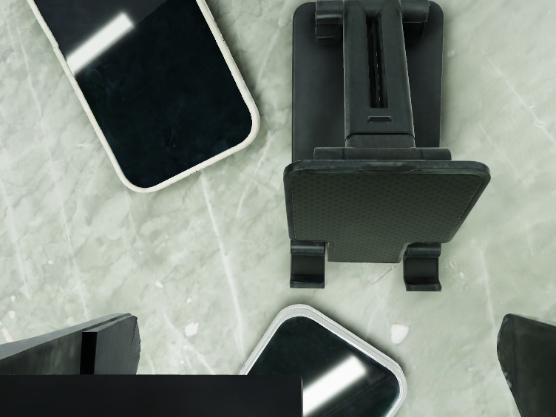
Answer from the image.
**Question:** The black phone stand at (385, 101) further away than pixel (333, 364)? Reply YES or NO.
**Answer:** NO

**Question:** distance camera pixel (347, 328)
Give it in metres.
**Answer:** Roughly 0.291 m from the viewpoint.

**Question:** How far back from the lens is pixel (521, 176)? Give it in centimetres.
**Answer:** About 27.8 cm from the camera.

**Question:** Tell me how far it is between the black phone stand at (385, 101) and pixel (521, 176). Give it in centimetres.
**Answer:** They're about 10.0 cm apart.

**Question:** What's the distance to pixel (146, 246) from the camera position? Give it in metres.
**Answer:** Its depth is about 0.294 m.

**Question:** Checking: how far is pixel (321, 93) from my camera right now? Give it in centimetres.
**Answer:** Close to 27.2 cm.

